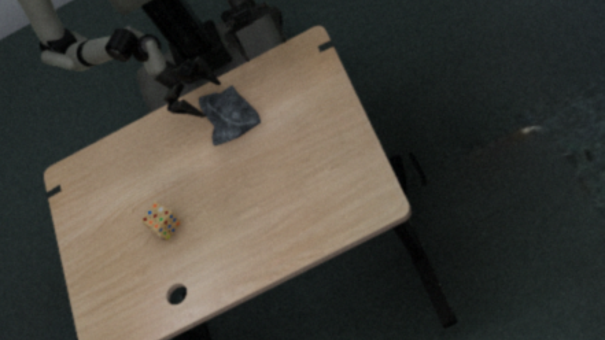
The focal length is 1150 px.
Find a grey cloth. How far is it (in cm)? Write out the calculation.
Pixel: (228, 122)
Edges: (210, 120), (251, 105)
Apparent span = sqrt((251 - 210)**2 + (120 - 105)**2) = 44 px
Actual span ~ 10.9 cm
Distance from the camera = focal length * actual span / apparent span = 1150 * 10.9 / 44 = 284.9 cm
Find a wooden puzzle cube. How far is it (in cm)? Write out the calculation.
Pixel: (157, 225)
Edges: (147, 211), (175, 231)
Apparent span = sqrt((175 - 147)**2 + (231 - 211)**2) = 34 px
Actual span ~ 7.8 cm
Distance from the camera = focal length * actual span / apparent span = 1150 * 7.8 / 34 = 263.8 cm
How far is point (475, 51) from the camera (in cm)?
345.0
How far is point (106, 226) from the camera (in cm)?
274.4
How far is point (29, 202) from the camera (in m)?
3.822
